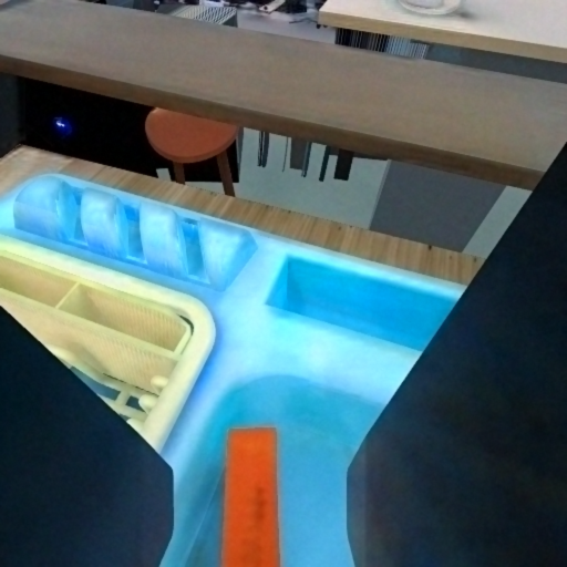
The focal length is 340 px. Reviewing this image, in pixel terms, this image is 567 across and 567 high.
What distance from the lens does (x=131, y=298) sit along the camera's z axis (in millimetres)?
142

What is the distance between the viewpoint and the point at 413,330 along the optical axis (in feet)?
0.598

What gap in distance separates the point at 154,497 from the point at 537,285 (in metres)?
0.057

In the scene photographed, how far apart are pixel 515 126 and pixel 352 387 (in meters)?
0.216

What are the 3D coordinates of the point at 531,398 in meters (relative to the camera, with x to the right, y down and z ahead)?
(0.013, 0.006, 0.018)

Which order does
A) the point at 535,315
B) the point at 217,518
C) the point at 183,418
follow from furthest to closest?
the point at 217,518 > the point at 183,418 > the point at 535,315

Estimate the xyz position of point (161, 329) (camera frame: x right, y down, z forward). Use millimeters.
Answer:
(-53, 20, 148)

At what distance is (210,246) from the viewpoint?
0.484ft

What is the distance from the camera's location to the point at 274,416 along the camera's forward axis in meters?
0.168

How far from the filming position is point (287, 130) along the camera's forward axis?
0.760 ft

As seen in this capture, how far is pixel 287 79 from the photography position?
258 millimetres

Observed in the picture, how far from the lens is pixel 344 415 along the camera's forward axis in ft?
0.474

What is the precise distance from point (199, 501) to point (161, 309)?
78 mm

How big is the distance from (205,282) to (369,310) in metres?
0.086

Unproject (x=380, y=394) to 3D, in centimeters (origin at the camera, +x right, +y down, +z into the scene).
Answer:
(3.6, 4.2, 12.9)

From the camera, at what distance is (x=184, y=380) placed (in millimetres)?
122

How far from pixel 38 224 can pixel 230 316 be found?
106 millimetres

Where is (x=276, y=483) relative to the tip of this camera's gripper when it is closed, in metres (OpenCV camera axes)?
(0.002, 0.019, 0.038)

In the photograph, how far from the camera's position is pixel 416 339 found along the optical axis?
0.608ft

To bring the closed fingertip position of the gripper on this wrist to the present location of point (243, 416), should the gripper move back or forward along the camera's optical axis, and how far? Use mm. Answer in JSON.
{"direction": "forward", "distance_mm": 92}

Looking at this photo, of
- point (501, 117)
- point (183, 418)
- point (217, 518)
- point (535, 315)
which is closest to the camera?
point (535, 315)

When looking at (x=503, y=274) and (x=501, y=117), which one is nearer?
(x=503, y=274)

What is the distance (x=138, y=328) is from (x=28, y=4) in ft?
1.277

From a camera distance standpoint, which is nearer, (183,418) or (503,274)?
(503,274)

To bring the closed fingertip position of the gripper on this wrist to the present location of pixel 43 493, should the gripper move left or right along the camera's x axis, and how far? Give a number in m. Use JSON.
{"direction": "left", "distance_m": 0.016}

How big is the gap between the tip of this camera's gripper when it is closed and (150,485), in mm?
21

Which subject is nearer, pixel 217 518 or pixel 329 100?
pixel 217 518
